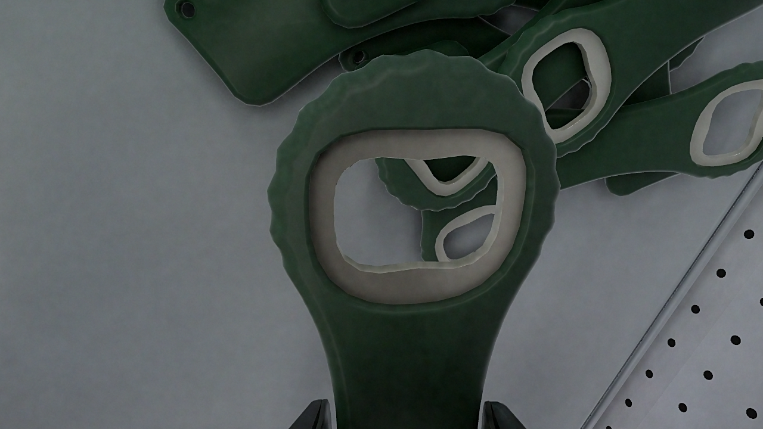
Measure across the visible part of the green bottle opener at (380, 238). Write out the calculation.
Physical size ≈ 4.3 cm
Edges: (271, 238), (545, 238)
Size in pixels = 545 − 271 = 274 px
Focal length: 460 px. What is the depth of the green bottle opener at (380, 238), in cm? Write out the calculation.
Depth = focal length × physical size ÷ size in pixels = 460 × 4.3 ÷ 274 = 7.2 cm
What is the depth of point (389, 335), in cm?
7.6
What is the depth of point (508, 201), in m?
0.07
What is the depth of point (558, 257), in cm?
21.7
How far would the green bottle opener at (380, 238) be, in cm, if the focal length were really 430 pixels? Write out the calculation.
Depth = focal length × physical size ÷ size in pixels = 430 × 4.3 ÷ 274 = 6.7 cm
